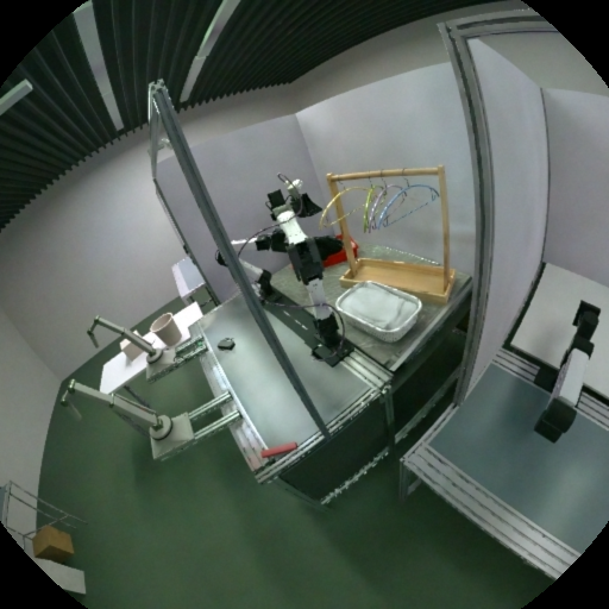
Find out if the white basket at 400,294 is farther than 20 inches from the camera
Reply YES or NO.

YES.

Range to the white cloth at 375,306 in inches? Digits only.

40.8

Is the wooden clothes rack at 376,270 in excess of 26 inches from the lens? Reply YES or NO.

YES.

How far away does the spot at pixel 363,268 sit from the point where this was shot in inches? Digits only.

57.5

